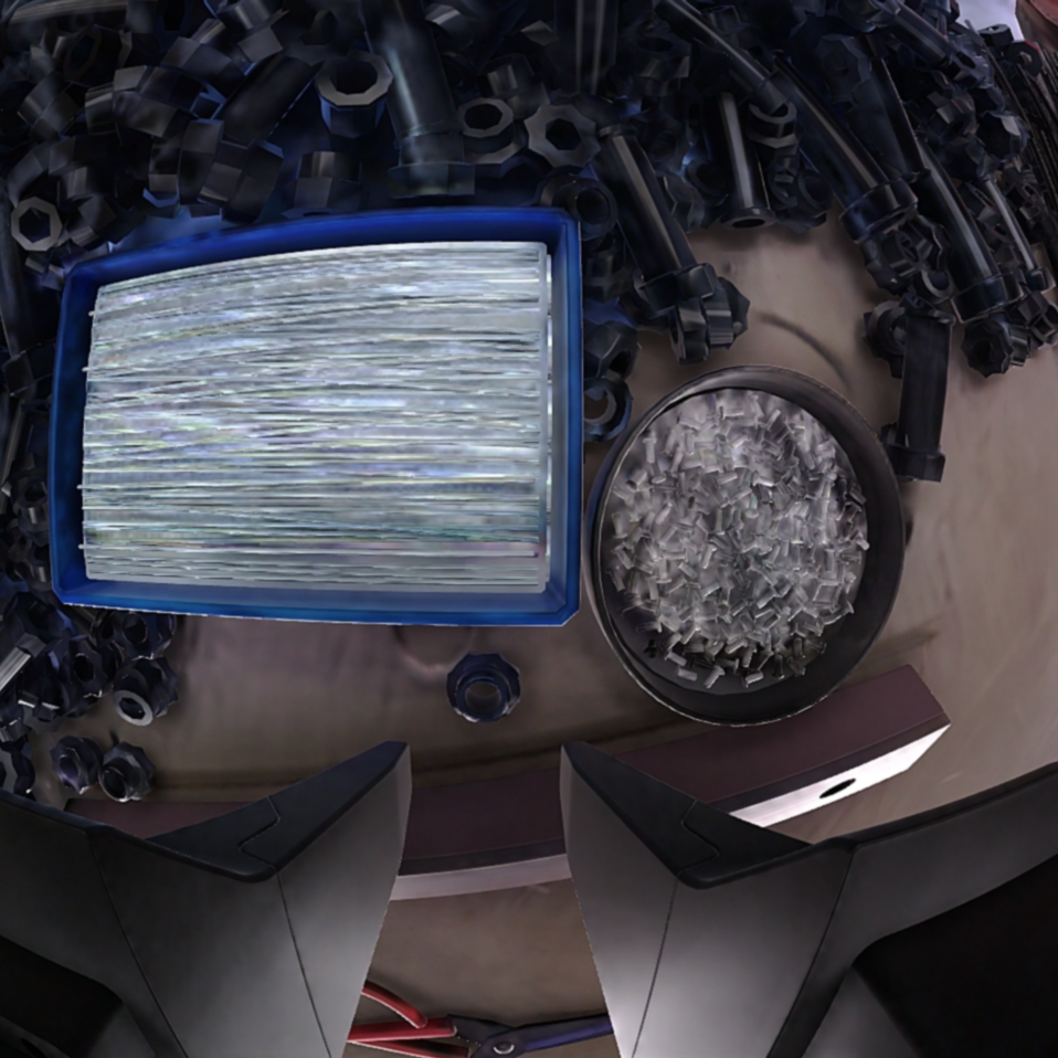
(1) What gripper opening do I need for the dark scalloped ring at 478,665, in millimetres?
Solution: About 18 mm
